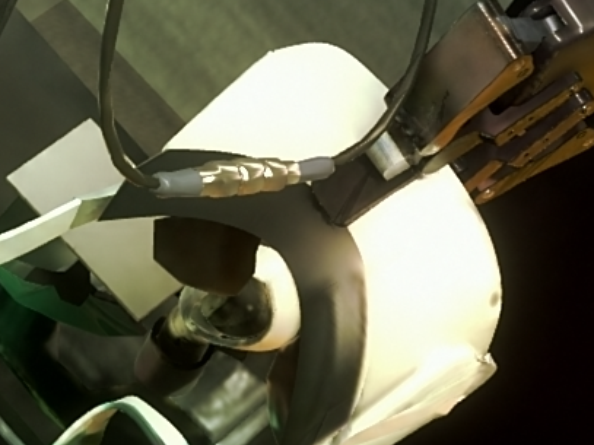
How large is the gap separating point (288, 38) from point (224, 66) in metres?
0.069

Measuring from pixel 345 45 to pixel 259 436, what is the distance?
1192mm

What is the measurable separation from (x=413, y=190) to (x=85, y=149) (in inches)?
10.14

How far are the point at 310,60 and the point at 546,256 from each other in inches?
32.85

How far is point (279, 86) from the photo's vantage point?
116.8cm

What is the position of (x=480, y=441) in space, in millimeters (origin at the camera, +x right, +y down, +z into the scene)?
(133, 158, 2177)

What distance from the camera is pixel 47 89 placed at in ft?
5.071

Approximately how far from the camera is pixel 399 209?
113.7 cm

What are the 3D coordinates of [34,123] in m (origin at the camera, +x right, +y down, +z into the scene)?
(-0.134, -0.051, 1.534)

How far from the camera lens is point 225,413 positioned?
1479mm

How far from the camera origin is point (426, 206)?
1.135 metres

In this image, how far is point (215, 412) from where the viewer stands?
1.478 m

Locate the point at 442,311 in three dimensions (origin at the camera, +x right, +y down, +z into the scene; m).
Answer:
(0.055, 0.033, 1.131)

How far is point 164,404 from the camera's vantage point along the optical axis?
147.3 centimetres

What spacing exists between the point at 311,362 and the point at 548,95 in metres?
0.134

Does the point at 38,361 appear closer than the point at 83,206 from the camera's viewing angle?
No

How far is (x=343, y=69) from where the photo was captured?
116.1 cm

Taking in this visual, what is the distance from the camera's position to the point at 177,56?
102.10 inches

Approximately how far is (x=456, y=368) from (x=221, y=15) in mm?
1517
